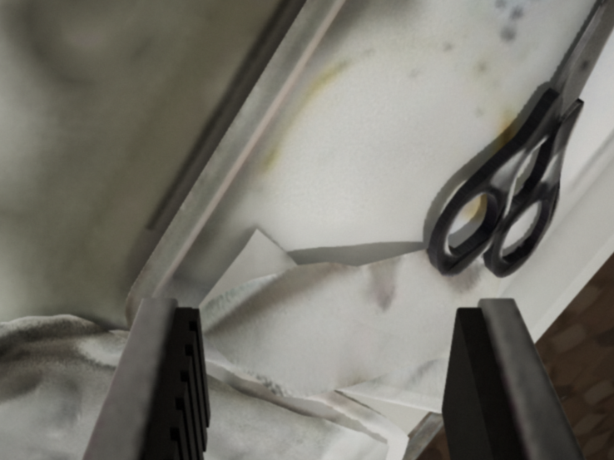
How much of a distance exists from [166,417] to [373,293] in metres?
0.220

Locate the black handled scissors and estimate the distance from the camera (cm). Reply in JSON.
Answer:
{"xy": [543, 126], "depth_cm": 29.1}

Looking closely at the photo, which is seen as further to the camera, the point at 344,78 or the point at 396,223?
the point at 396,223

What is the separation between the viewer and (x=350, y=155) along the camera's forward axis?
10.95 inches

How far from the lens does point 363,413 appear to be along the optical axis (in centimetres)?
36.8

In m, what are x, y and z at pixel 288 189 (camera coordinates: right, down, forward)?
(-0.007, -0.015, 0.277)

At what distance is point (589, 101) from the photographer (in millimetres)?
306

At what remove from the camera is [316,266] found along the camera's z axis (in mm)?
289

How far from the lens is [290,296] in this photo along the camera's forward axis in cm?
28.6

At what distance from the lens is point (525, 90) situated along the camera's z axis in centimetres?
29.1

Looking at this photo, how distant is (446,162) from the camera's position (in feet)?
0.974

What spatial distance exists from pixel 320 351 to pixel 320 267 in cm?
3.6

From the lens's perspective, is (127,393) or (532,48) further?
(532,48)

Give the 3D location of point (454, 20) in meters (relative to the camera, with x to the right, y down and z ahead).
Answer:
(0.050, -0.071, 0.262)

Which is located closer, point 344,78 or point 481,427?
point 481,427

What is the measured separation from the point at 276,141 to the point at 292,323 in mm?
72

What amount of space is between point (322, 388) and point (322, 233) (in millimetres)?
65

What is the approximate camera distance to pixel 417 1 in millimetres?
252
